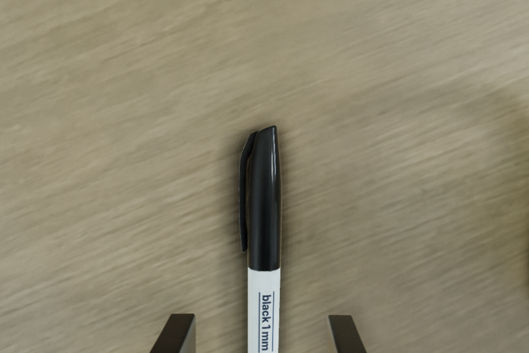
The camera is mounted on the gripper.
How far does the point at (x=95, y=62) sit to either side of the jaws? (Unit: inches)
2.6 inches left
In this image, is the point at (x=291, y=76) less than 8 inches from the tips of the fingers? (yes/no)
yes
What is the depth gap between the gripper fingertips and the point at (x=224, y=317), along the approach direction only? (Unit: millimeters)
roughly 42 millimeters
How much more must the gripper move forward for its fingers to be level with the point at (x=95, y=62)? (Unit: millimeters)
roughly 42 millimeters
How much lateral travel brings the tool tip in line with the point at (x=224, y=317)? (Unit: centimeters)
1.6 centimeters left
